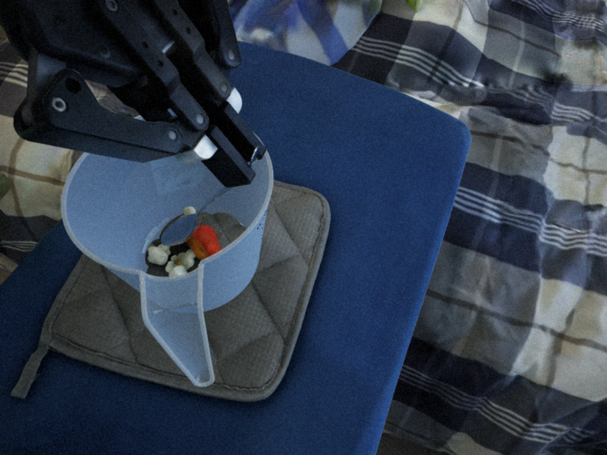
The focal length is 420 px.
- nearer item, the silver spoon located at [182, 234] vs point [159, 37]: Point [159, 37].
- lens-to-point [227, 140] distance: 217 millimeters.
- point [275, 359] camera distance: 337 millimeters.
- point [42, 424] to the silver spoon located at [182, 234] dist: 173 millimeters.
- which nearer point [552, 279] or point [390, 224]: Point [390, 224].
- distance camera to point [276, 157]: 456 millimeters.
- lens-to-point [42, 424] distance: 314 millimeters.
